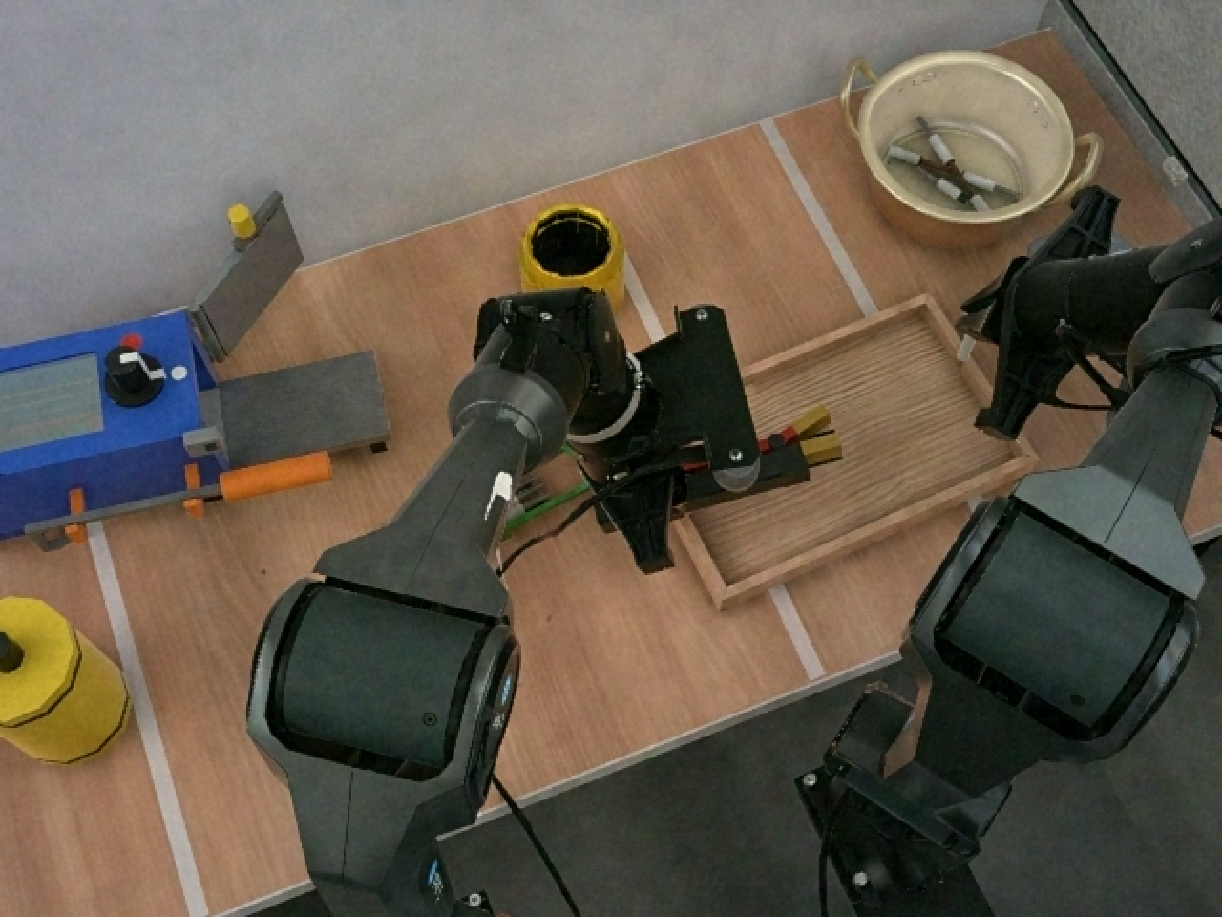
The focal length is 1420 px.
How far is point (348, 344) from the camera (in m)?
1.103
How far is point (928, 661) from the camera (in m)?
0.566
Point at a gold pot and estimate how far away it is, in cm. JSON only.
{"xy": [986, 127], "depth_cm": 117.8}
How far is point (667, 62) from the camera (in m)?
1.082
